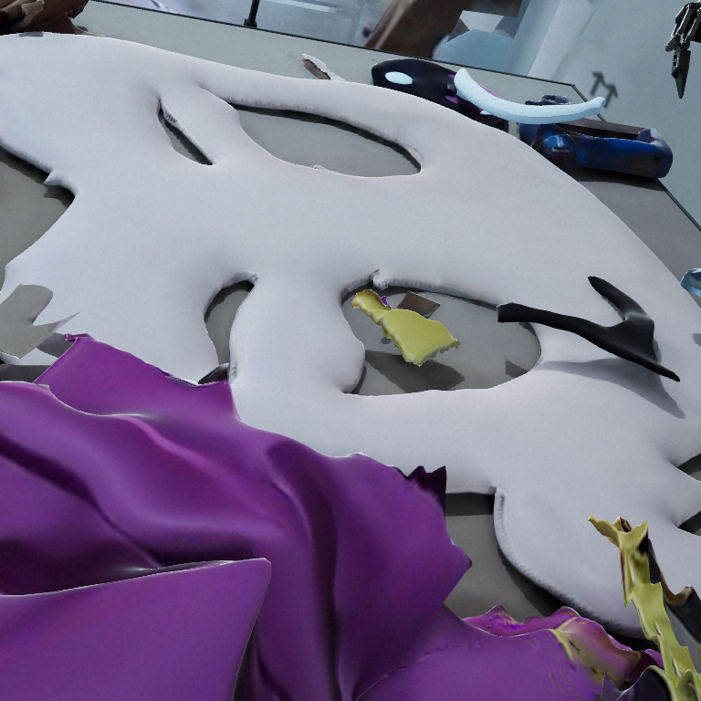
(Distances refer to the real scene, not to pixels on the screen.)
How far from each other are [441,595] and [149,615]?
30.2cm

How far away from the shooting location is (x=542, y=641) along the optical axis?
819 millimetres

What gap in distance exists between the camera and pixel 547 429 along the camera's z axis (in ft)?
3.547

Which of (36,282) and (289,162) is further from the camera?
(289,162)

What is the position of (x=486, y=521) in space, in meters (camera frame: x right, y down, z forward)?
(0.108, 0.135, 0.983)

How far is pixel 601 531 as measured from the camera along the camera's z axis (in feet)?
2.780

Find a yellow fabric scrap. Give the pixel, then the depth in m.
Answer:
(679, 647), 0.799 m

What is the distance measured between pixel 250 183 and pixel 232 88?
258 millimetres

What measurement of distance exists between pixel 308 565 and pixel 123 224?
1.781 feet

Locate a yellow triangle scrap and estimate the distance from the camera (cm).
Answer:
(425, 341), 112.2 cm

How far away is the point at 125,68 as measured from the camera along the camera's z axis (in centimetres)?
145.9

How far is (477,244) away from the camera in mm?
1344

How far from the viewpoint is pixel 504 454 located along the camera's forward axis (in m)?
1.031

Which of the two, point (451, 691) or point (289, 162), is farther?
point (289, 162)

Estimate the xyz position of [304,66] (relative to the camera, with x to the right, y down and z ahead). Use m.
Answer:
(-0.063, -0.386, 1.689)

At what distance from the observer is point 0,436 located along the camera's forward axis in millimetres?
633

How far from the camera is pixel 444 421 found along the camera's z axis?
3.439 feet

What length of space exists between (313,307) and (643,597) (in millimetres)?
450

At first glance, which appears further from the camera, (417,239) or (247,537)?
(417,239)
